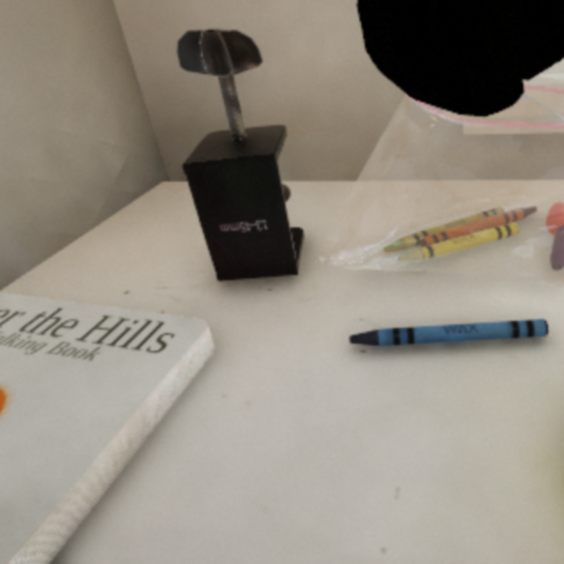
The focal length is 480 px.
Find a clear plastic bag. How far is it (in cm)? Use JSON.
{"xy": [450, 180], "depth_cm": 23.1}
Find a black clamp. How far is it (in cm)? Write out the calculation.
Pixel: (231, 168)
Opposite edges: (214, 28), (256, 278)
Span in pixels = √((256 - 214)² + (278 - 28)²) = 254 px
Actual span ≈ 12.5 cm
Depth = focal length × actual span / span in pixels = 480 × 12.5 / 254 = 23.6 cm
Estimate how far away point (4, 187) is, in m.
0.292
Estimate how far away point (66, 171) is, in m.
0.335
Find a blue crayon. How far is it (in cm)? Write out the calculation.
Pixel: (522, 332)
Opposite edges: (349, 339), (548, 327)
Span in pixels = √((548 - 349)² + (339 - 327)²) = 199 px
Actual span ≈ 8.5 cm
Depth = focal length × actual span / span in pixels = 480 × 8.5 / 199 = 20.5 cm
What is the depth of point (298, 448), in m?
0.171
